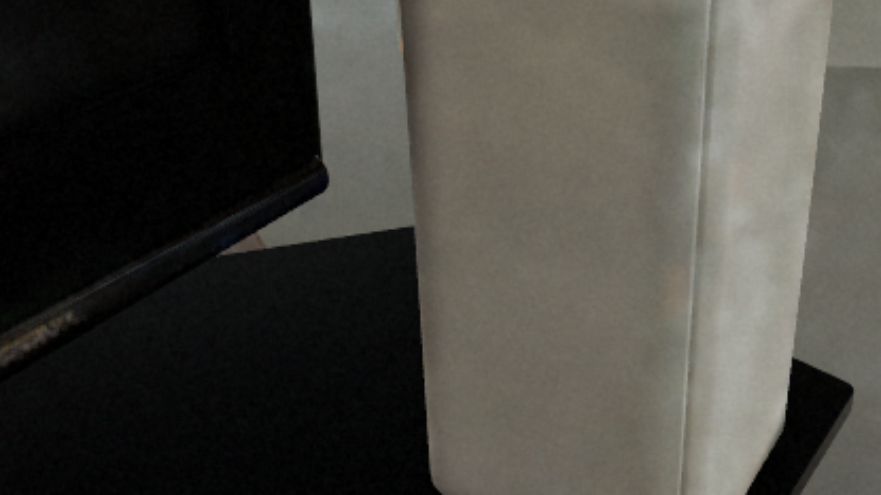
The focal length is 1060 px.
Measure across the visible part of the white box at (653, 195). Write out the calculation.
Actual span ≈ 12.2 cm
Opposite edges: (411, 190), (810, 199)
Span in the image = sqrt((810 - 411)^2 + (199 - 190)^2) = 399 px
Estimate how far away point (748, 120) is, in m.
0.264
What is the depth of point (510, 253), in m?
0.295
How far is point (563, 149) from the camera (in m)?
0.271
